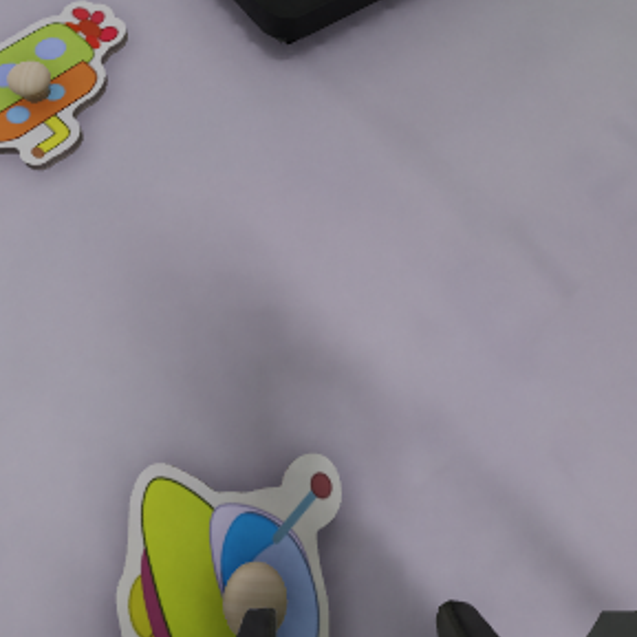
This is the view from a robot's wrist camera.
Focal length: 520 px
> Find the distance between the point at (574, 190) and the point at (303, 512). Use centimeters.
I get 12.4 cm.
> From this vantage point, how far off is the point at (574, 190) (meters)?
It's roughly 0.166 m from the lens.
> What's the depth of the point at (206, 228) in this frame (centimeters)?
The point at (206, 228) sits about 14.9 cm away.
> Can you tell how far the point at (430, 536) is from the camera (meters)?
0.137 m.
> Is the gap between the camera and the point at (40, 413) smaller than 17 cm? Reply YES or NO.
YES.
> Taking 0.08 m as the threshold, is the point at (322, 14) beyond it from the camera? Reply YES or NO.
YES.
